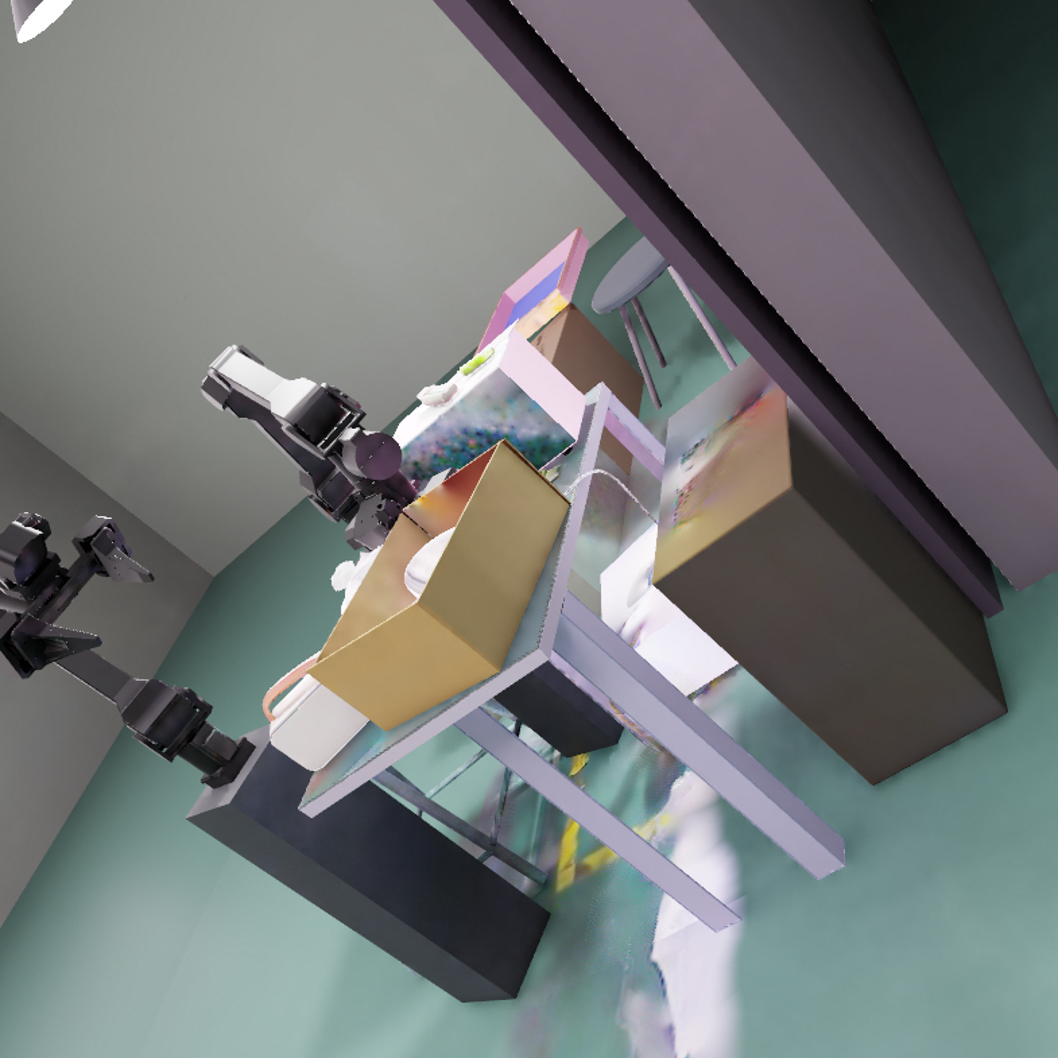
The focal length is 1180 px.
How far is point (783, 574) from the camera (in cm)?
133.0
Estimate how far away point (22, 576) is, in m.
1.22
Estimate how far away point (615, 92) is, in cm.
123.5
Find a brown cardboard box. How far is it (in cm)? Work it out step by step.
Location: (378, 657)
Edges: (372, 721), (529, 461)
Size in pixels = sqrt((529 - 372)**2 + (721 - 461)**2) = 304 px
Actual size ~ 34.2 cm
Distance = focal length * actual size / size in pixels = 1180 * 34.2 / 304 = 132.8 cm
